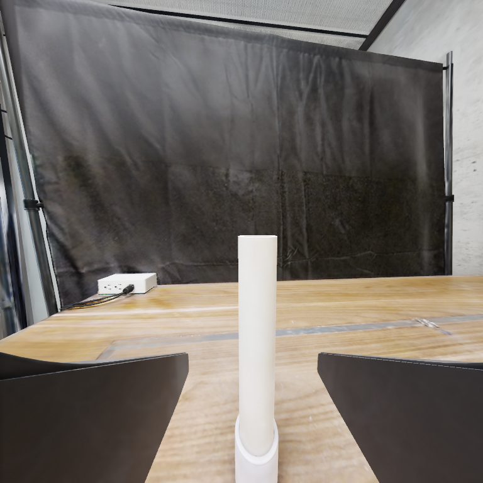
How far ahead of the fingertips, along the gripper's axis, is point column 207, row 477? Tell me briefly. Something like 2.1 cm.
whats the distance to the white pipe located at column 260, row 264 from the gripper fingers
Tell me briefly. Something like 5.5 cm.
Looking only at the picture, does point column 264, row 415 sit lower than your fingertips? Yes.
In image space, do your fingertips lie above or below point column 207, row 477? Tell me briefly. The fingertips appear above point column 207, row 477 in the image.
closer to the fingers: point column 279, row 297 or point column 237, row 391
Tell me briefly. Looks like point column 237, row 391.
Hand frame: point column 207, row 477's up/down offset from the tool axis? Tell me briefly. Moving 12.6 cm down aligns it.
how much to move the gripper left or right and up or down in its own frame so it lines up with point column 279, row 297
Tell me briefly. Shift 10.4 cm right and 13.0 cm down.
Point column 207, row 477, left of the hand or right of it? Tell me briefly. My answer: left.
